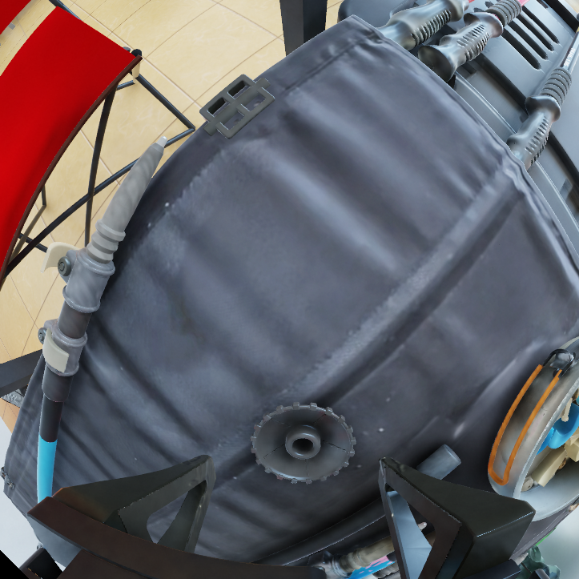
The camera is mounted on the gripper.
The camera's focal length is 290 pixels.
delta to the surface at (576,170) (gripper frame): right by 31.8 centimeters, up by 20.8 centimeters, forward by 10.4 centimeters
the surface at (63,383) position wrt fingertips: left by 14.6 centimeters, up by 1.9 centimeters, forward by 1.7 centimeters
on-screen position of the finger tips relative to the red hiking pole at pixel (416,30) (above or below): below
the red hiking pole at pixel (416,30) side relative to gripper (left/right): right
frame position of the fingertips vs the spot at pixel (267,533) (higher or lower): higher
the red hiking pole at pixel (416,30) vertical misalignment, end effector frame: up by 29.0 centimeters
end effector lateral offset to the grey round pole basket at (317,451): right by 1.0 centimeters
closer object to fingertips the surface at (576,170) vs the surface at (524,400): the surface at (524,400)
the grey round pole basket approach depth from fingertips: 2.2 centimeters
